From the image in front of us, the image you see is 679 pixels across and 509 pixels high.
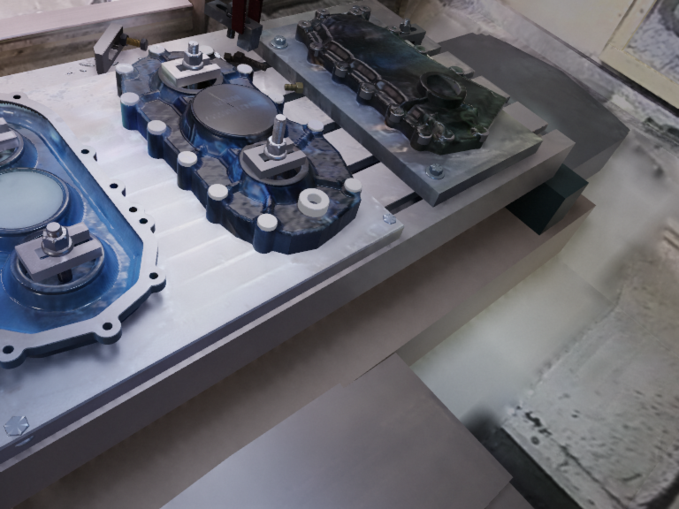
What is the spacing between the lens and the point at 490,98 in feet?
3.35

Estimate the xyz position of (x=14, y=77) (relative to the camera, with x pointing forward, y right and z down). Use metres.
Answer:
(0.884, -0.509, -0.278)

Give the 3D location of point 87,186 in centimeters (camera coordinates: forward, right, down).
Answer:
(70.5, -31.5, -8.4)

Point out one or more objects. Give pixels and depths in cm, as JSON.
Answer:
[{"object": "dark casting", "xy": [469, 106], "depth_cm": 96.6}, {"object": "steel clamp", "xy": [177, 69], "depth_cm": 81.2}, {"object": "metal clamp", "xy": [110, 48], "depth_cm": 93.0}, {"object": "dark clamp", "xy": [216, 11], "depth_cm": 93.6}]

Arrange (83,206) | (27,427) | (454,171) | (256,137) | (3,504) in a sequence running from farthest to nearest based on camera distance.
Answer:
(454,171) → (256,137) → (83,206) → (3,504) → (27,427)

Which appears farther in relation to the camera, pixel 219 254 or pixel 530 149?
pixel 530 149

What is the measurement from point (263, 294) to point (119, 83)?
0.41 metres

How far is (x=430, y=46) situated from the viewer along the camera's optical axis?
4.066 feet

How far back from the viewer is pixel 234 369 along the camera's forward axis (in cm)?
73.2

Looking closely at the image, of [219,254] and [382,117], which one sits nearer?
[219,254]

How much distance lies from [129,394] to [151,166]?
0.33m

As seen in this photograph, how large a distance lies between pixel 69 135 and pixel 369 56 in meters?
0.53

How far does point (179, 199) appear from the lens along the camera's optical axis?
754 millimetres

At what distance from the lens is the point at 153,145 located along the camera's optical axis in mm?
774

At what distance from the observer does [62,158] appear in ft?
2.39

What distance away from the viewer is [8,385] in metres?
0.55

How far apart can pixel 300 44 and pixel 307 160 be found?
405 millimetres

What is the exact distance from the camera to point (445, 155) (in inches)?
36.87
